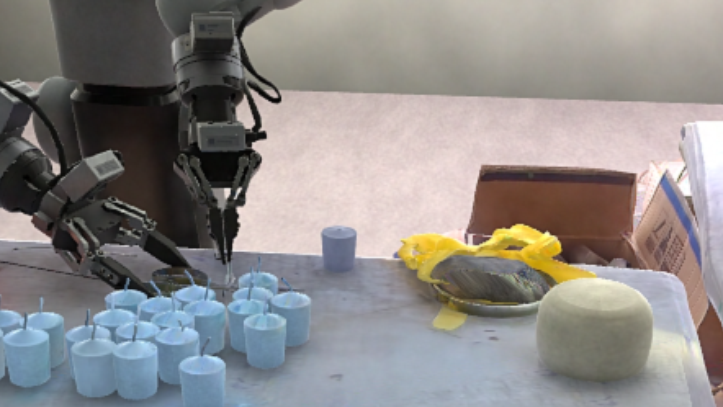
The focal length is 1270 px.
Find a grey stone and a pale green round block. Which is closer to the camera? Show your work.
Grey stone: pixel (467, 268), depth ≈ 129.7 cm
Pale green round block: pixel (614, 342), depth ≈ 113.2 cm
Depths: 113.2 < 129.7
Answer: pale green round block
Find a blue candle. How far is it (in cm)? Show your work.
Pixel: (92, 371)
Edges: (93, 331), (93, 396)
Size in the image = 396 − 331 = 65 px
Real size ≈ 5.6 cm
Depth = focal length × real size / size in the image = 1270 × 5.6 / 65 = 109.4 cm
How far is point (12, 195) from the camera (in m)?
1.288
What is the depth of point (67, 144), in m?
1.855
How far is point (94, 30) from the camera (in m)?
1.728
